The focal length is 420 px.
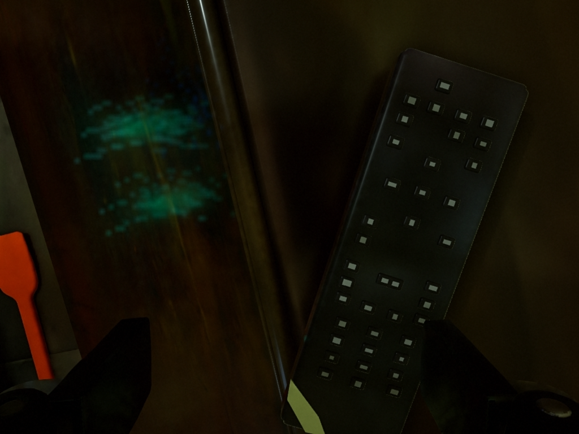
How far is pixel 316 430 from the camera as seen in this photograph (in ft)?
0.585

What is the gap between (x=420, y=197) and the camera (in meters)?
0.164

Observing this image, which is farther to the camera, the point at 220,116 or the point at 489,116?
the point at 220,116

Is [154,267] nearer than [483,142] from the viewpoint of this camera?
No

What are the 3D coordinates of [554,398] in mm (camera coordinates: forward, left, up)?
(71, -44, -30)

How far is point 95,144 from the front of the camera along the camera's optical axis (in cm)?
28.6

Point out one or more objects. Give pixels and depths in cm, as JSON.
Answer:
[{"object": "black remote", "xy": [405, 250], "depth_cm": 16.7}]

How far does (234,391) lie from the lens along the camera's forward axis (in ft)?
0.785

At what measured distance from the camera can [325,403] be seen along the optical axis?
0.580 feet

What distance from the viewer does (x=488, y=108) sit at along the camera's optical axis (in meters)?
0.160

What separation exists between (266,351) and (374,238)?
8.3 centimetres

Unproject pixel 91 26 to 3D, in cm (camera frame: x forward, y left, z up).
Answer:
(24.7, 11.5, 11.1)

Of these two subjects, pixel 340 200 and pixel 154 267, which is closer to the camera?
pixel 340 200

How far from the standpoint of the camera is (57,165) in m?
0.349

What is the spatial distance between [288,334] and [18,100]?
0.336 meters

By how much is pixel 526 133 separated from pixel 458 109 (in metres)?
0.050

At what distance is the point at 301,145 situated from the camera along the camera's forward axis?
0.617ft

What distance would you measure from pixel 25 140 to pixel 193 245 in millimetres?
265
